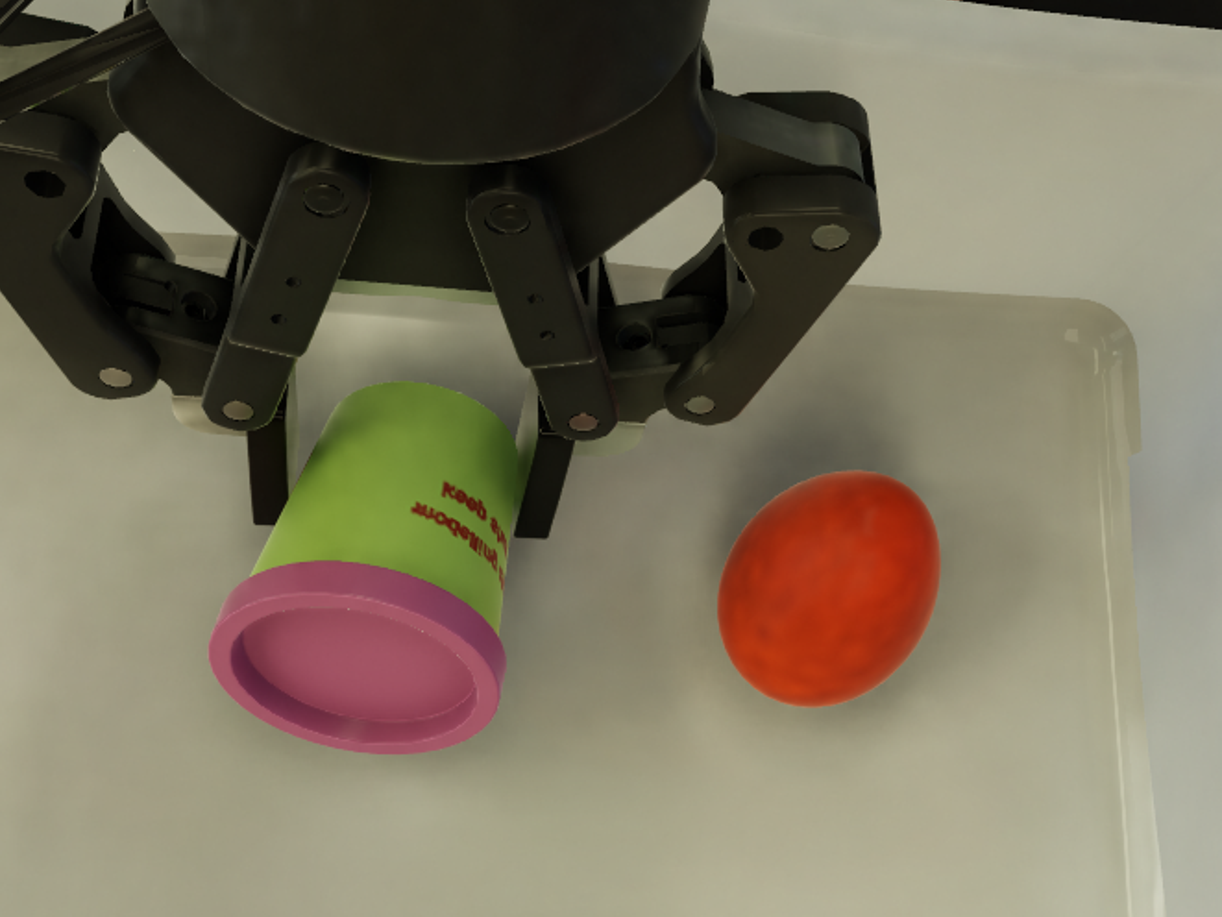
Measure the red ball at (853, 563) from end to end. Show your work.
Actual size ≈ 5.0 cm
Endpoints: (741, 676), (920, 497)
Size in the image = √((920 − 741)² + (676 − 497)²) = 253 px
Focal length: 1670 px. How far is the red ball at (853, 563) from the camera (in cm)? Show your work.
Depth = focal length × actual size / size in the image = 1670 × 5.0 / 253 = 33.0 cm
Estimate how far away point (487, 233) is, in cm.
24.0
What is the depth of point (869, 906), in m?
0.34
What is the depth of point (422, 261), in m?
0.25
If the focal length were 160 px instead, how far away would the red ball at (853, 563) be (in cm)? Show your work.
Depth = focal length × actual size / size in the image = 160 × 5.0 / 253 = 3.2 cm
